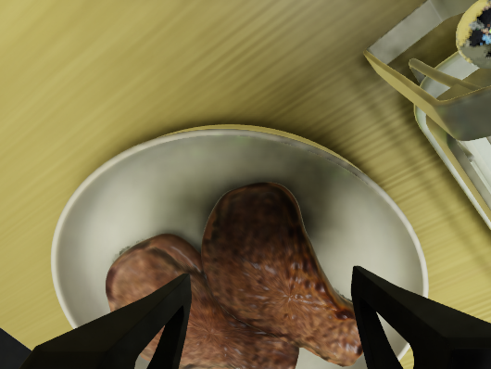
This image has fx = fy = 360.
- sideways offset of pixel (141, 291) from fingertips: left 8.0 cm
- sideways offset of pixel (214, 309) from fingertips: left 3.5 cm
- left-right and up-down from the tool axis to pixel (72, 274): left 11.8 cm, down 3.1 cm
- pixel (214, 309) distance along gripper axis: 5.2 cm
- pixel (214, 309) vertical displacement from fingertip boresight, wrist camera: down 5.9 cm
